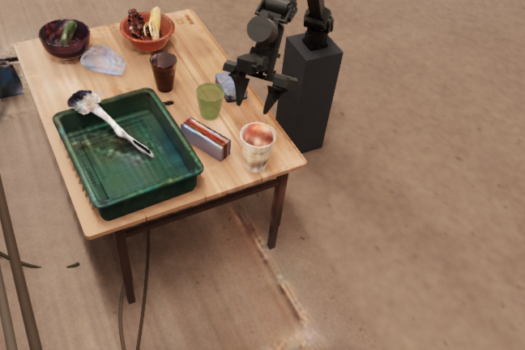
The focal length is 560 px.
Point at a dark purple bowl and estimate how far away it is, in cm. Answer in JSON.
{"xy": [53, 31], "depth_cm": 168.6}
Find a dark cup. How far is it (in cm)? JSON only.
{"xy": [161, 61], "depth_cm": 159.6}
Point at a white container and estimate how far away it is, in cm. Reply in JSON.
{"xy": [255, 154], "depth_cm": 137.2}
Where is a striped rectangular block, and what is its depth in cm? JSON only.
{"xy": [198, 130], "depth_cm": 145.0}
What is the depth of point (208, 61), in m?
1.737
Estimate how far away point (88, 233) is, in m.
1.268
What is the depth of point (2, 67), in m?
2.230
